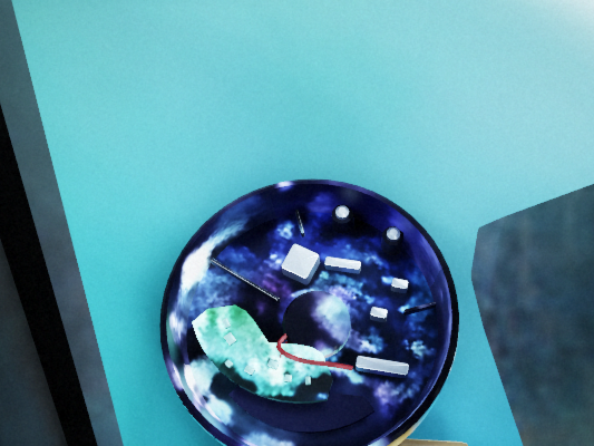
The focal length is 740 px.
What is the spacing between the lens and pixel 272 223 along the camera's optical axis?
15.9 cm

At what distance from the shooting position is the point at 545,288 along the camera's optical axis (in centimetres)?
9.5

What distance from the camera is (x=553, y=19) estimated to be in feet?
0.59

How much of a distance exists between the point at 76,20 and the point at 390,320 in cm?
10.5

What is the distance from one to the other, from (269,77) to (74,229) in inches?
2.24

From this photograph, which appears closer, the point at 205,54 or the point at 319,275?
the point at 319,275

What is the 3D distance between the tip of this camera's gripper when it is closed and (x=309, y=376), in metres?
0.03

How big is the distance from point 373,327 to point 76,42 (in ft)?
0.33

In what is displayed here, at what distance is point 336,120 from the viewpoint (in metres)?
0.17

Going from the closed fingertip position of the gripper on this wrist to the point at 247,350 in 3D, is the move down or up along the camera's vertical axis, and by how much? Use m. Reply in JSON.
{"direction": "down", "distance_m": 0.020}

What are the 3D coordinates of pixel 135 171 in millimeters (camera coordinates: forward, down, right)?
(170, -12, -37)

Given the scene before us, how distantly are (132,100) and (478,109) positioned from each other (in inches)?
3.22

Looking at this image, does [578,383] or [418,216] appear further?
[418,216]

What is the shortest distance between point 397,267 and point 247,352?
1.39 inches

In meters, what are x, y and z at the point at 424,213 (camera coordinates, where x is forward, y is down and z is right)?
(0.167, -0.002, 0.029)

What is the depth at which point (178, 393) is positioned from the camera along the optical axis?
135mm

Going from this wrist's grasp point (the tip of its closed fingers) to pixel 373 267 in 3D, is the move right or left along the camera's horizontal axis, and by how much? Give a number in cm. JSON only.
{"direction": "right", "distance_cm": 2.1}

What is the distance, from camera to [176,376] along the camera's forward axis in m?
0.14

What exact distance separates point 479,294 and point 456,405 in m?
0.04

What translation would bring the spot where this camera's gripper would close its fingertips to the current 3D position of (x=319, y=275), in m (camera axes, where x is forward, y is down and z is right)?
(0.019, 0.006, 0.010)

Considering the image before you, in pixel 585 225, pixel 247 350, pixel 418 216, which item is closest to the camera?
pixel 585 225

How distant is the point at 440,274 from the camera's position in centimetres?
14.2

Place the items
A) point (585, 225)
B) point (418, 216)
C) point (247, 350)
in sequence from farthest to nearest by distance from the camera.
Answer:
point (418, 216) > point (247, 350) > point (585, 225)

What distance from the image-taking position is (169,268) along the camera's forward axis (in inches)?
6.46

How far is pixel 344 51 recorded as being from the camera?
7.01 inches

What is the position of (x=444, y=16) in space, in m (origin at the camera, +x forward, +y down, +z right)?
(0.181, -0.051, 0.036)
